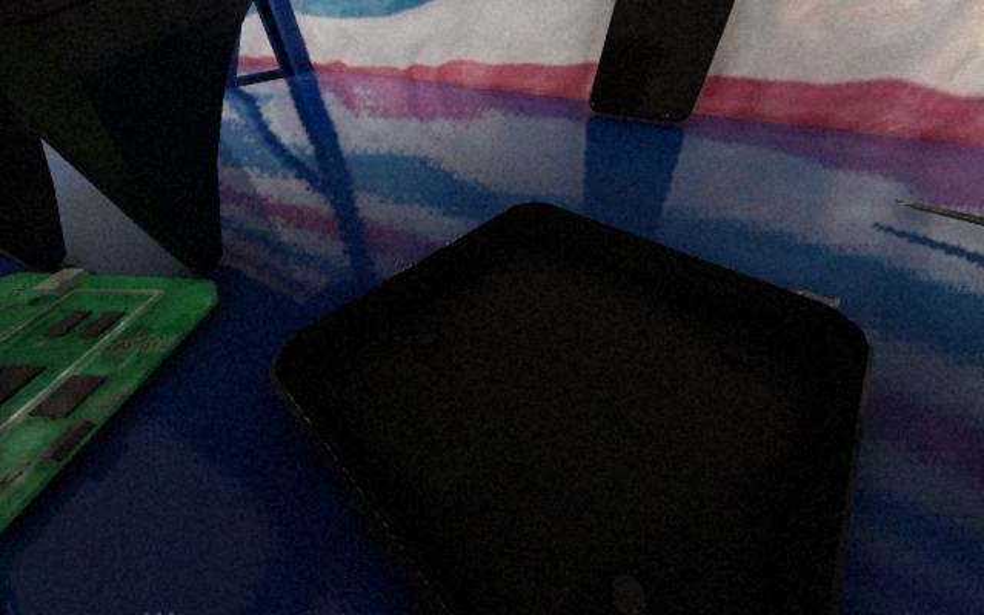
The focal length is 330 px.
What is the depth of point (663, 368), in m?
0.09
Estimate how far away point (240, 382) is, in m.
0.10
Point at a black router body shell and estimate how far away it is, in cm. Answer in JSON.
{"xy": [448, 383], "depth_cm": 9.1}
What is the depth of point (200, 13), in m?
0.10
